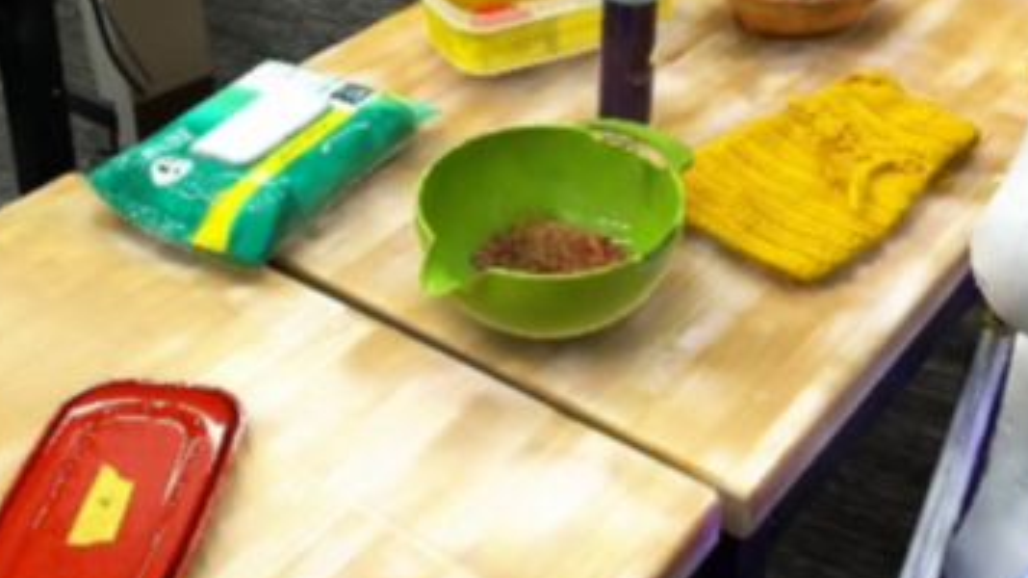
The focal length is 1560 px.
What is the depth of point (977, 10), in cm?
157.5
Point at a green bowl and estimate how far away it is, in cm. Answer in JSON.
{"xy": [593, 200], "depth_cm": 117.7}
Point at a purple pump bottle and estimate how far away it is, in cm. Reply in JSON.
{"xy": [616, 62], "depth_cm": 128.1}
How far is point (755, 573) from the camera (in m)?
1.064
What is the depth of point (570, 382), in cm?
105.4
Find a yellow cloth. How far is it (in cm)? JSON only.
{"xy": [801, 200], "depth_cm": 123.1}
